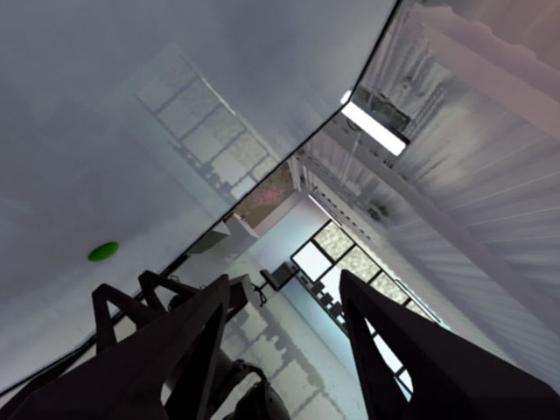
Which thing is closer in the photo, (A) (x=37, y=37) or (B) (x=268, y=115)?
(A) (x=37, y=37)

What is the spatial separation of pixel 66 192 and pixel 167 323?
15.3 cm

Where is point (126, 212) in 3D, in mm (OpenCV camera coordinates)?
(-159, 2, 224)

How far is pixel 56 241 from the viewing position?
184mm

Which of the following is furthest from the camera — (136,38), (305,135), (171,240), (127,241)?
(305,135)

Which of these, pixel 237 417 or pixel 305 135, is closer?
pixel 237 417

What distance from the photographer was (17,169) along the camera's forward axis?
121 mm

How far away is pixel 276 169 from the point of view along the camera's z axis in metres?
0.525

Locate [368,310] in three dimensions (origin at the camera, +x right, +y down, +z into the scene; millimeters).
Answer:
(33, 37, 78)

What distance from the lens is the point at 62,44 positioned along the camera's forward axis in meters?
0.095

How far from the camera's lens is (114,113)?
13.5 centimetres

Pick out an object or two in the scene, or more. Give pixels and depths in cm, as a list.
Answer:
- small green disc (95, 256): 23.4 cm

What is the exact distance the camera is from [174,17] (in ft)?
0.386

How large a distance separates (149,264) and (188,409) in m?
0.388

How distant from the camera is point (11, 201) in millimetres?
132

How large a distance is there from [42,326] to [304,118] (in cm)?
50.3

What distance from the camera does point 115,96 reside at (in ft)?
0.419

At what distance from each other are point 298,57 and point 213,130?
4.88 inches
